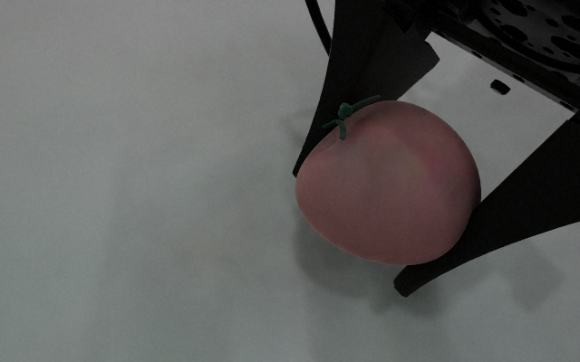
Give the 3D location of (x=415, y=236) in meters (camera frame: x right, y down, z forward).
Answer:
(0.034, 0.015, 0.087)

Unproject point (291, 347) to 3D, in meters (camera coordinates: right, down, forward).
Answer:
(0.001, 0.072, 0.138)

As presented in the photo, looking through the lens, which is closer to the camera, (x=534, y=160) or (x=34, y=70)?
(x=534, y=160)

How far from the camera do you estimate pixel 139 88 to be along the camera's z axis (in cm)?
23.4

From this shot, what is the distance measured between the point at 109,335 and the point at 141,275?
0.093ft

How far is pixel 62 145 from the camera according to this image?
0.688ft

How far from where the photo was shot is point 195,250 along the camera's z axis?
0.164m

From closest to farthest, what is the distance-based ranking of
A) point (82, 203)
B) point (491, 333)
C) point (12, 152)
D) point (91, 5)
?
point (491, 333)
point (82, 203)
point (12, 152)
point (91, 5)

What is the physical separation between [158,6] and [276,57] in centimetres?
13.8

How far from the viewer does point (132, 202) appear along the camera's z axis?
0.598 feet

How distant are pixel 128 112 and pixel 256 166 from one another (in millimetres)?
105

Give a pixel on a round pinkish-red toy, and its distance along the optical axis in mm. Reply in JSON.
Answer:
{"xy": [389, 175], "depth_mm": 84}

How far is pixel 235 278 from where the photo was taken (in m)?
0.155

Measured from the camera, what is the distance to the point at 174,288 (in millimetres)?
155

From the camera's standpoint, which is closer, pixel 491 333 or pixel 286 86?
pixel 491 333

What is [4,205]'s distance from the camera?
18.8 centimetres

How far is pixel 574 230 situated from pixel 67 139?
297mm

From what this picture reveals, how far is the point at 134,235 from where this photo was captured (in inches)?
6.74
